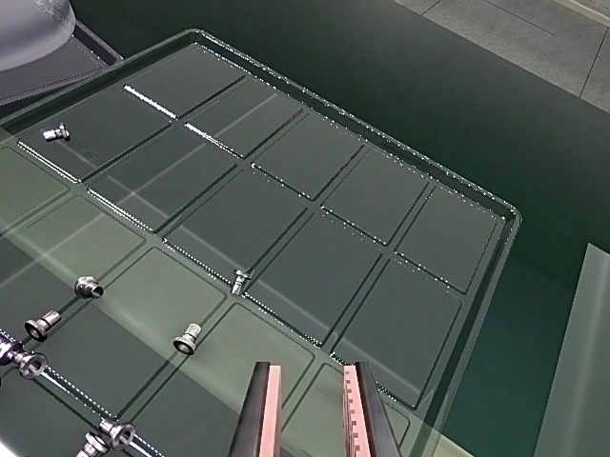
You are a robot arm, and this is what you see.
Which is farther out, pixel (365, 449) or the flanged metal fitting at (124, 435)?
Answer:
the flanged metal fitting at (124, 435)
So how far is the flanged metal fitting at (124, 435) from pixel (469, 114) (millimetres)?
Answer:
310 millimetres
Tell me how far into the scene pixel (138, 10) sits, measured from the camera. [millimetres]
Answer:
344 millimetres
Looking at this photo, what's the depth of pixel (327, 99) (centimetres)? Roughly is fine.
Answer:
33 centimetres
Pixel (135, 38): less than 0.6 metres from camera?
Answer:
yes
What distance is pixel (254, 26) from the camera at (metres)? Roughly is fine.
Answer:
0.37 metres
